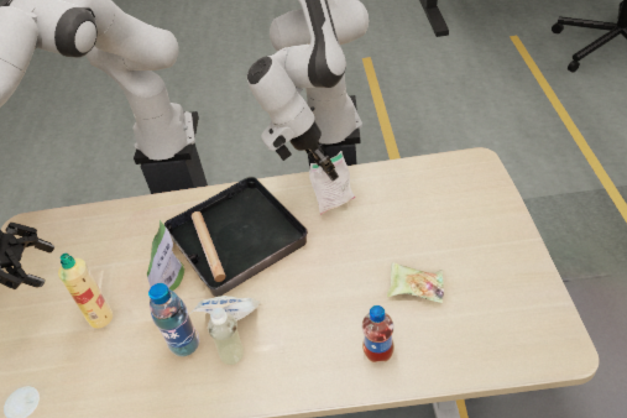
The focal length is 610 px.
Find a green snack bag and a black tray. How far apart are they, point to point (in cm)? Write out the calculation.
Green snack bag: at (430, 288), depth ≈ 135.0 cm
Black tray: at (254, 226), depth ≈ 158.0 cm
Gap across the image ≈ 41.6 cm
Depth gap = 158.0 - 135.0 = 23.0 cm
Total distance = √(gap across the image² + depth gap²) = √(41.6² + 23.0²) = 47.5 cm
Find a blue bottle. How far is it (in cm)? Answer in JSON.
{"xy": [170, 313], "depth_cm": 122.7}
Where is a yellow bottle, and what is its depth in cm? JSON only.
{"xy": [87, 296], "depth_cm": 134.0}
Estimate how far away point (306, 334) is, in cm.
133.6
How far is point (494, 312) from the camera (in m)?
1.310
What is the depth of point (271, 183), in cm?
169.4
